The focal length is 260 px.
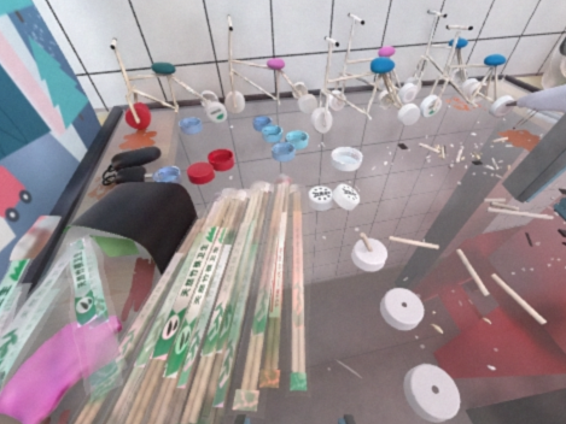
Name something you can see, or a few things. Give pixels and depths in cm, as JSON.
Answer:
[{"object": "wrapped chopsticks", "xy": [200, 318], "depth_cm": 18.6}, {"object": "white bottle cap", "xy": [421, 383], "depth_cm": 15.0}]

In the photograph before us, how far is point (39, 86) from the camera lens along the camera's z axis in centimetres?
30.9

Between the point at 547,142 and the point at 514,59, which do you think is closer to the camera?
the point at 547,142

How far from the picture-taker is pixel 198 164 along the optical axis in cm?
32.3

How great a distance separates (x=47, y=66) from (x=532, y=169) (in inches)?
18.99

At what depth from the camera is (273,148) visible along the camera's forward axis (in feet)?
1.16

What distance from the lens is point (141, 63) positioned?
1.426 ft

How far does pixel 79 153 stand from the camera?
353 mm

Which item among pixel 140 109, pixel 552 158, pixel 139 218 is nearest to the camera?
pixel 552 158

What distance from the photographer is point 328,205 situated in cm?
27.5

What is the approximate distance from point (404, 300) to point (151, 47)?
0.50m

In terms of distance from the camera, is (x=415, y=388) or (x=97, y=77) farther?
(x=97, y=77)

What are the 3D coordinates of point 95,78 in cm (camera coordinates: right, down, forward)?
(-29.9, -21.1, 43.9)

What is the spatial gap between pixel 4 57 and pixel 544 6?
826 mm

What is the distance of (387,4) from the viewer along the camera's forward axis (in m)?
0.44

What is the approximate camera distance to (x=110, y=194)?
10.87 inches

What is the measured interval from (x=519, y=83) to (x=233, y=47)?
22.54 inches

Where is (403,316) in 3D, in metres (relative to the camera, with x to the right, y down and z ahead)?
(0.090, 0.078, 0.181)
